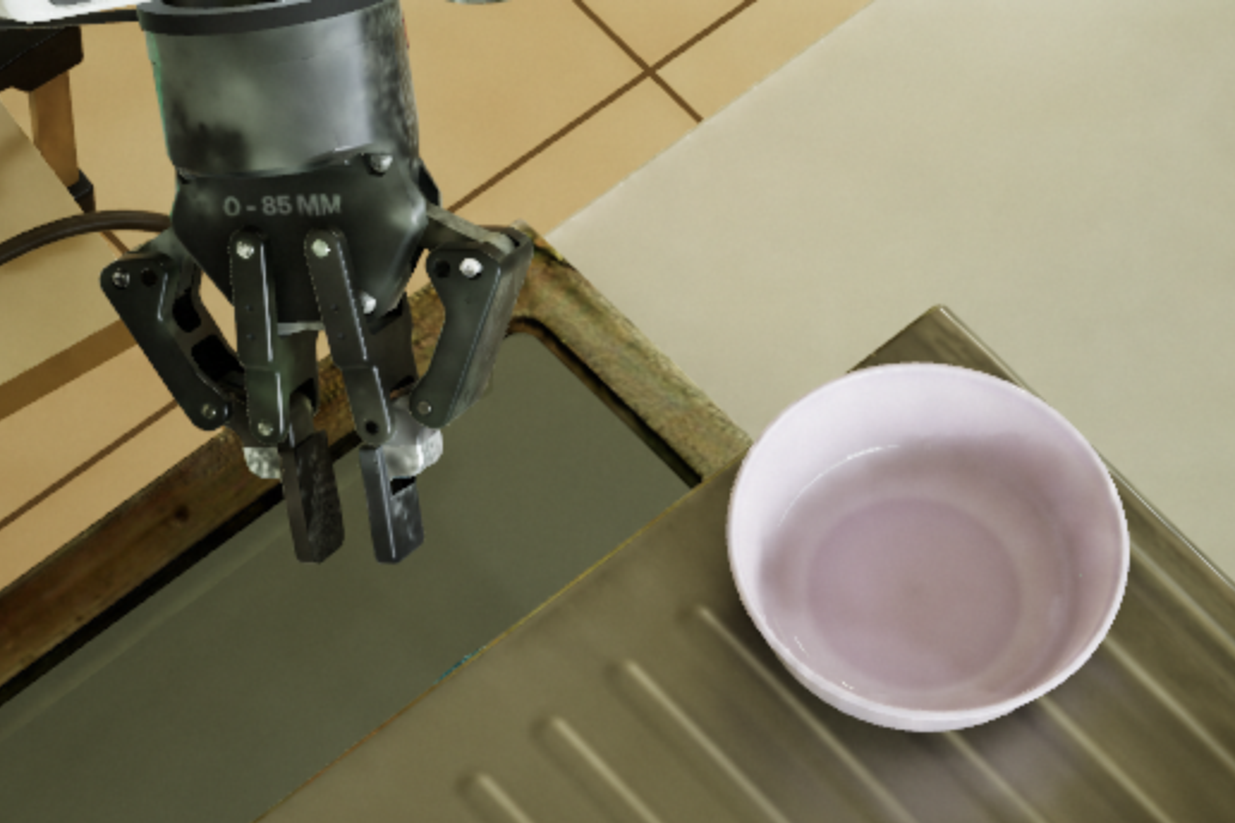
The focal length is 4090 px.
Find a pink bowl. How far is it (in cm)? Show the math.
Position in the image: (953, 510)
Opposite edges: (756, 627), (1098, 457)
Apparent size = sqrt((1098 - 756)**2 + (627 - 457)**2) = 382 px
Actual size ~ 11.2 cm
Depth = focal length * actual size / apparent size = 4090 * 11.2 / 382 = 119.9 cm
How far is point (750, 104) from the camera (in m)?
1.608
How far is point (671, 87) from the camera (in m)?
2.731
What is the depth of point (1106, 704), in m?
1.207
